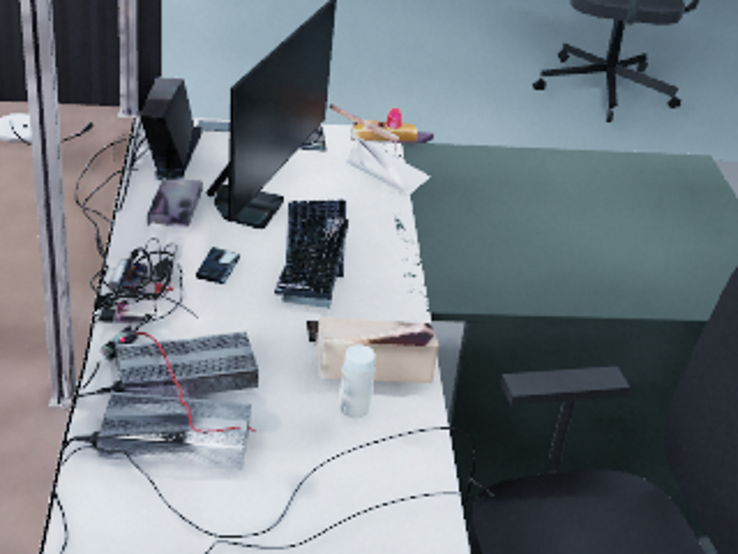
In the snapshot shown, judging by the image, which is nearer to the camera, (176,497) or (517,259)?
(176,497)

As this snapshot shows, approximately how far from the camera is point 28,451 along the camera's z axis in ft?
7.150

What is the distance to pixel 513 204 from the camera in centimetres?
304.5

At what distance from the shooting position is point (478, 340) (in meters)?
2.707

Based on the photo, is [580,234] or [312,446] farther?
[580,234]

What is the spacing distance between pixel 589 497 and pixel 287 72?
3.720 ft

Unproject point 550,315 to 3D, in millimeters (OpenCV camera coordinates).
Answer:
(401, 83, 2671)

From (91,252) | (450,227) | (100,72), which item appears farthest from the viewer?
(100,72)

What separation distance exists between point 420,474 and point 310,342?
423 mm

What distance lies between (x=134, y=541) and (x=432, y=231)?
3.813ft

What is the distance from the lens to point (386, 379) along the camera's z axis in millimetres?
2431

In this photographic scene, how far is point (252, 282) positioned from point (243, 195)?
0.643 ft

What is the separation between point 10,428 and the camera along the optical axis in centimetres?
222.3

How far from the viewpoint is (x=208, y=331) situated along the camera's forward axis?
2.514 meters

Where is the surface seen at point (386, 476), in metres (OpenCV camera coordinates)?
(0.032, 0.363, 2.217)

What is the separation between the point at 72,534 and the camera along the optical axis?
203.8 cm

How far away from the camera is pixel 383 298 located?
8.738ft
